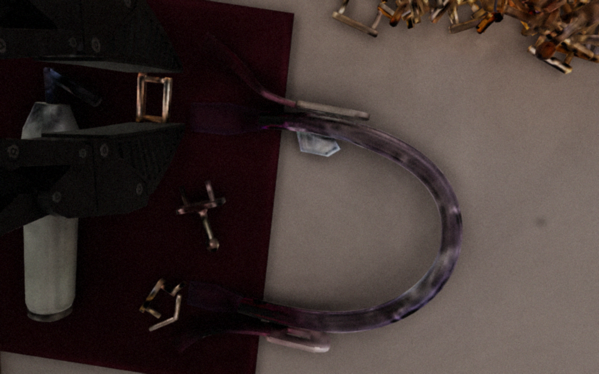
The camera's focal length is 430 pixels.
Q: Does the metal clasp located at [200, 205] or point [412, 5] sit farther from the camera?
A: the metal clasp located at [200, 205]
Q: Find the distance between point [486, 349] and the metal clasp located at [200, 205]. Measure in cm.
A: 18.0 cm
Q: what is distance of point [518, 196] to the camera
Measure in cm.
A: 22.7 cm
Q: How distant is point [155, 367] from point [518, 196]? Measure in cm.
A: 23.4 cm
